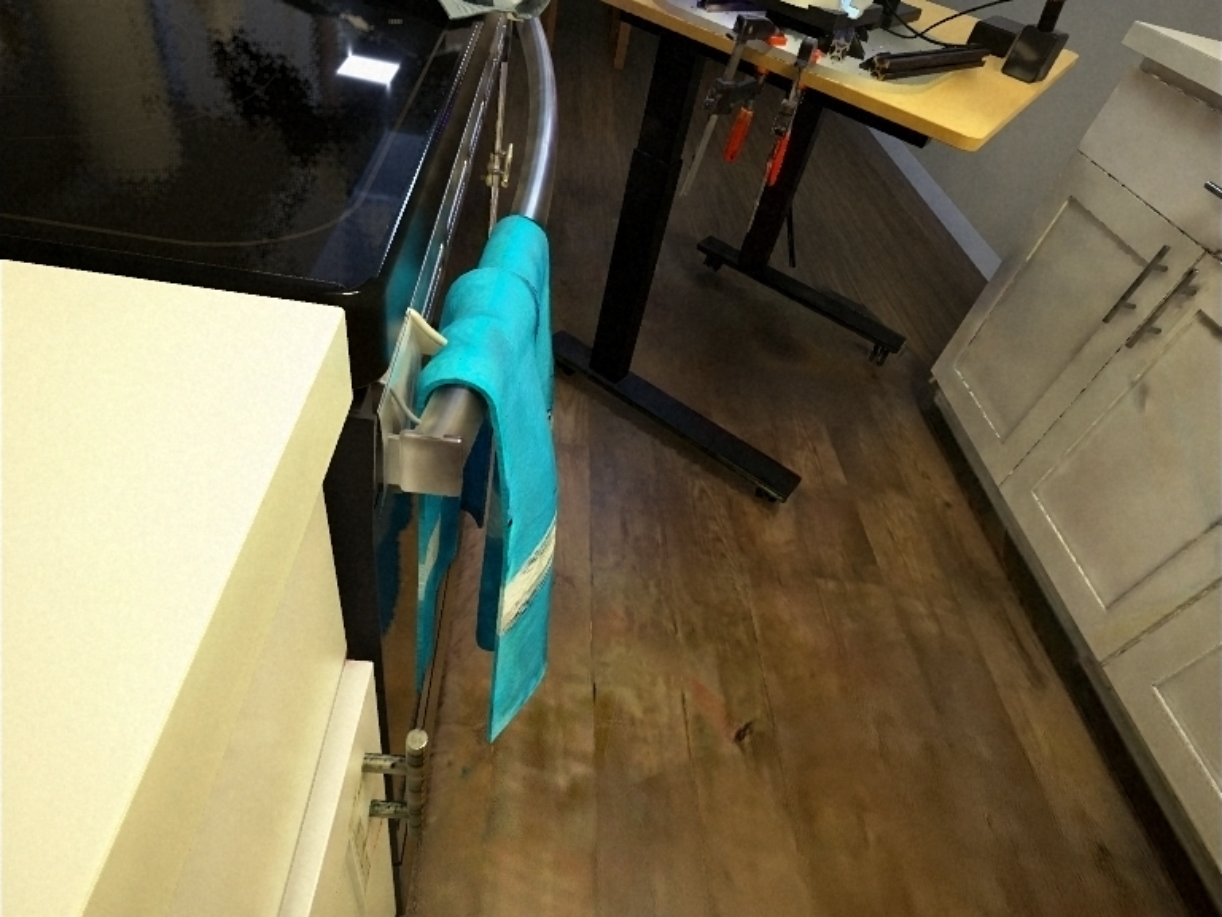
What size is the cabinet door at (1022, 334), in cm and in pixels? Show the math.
Actual span: about 56.7 cm
Edges: (954, 411), (1142, 200)
Span in pixels = sqrt((1142 - 954)^2 + (411 - 200)^2) = 283 px
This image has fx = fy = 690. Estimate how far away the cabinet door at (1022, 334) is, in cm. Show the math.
Distance from the camera = focal length * actual span / span in pixels = 690 * 56.7 / 283 = 138.2 cm
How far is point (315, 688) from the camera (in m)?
0.297
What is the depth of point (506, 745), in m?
1.032
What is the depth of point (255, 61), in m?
0.348
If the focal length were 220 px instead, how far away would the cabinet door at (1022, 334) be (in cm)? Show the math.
Distance from the camera = focal length * actual span / span in pixels = 220 * 56.7 / 283 = 44.1 cm
